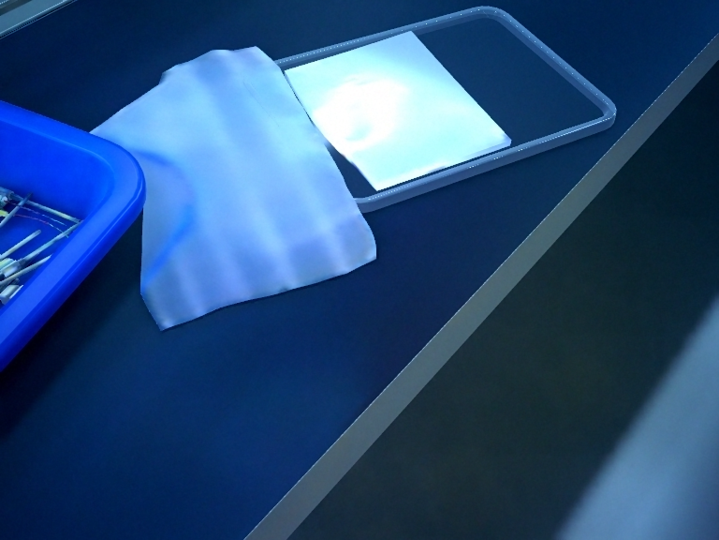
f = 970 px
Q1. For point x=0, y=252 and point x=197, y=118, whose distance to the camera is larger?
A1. Point x=197, y=118

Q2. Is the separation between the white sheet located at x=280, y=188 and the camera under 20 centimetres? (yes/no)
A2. No

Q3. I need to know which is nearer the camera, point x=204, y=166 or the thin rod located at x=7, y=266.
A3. The thin rod located at x=7, y=266

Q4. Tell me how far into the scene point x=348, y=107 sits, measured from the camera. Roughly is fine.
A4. About 48 centimetres

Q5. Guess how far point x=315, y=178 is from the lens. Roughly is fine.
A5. About 45 centimetres

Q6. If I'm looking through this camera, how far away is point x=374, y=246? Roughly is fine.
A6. About 43 centimetres

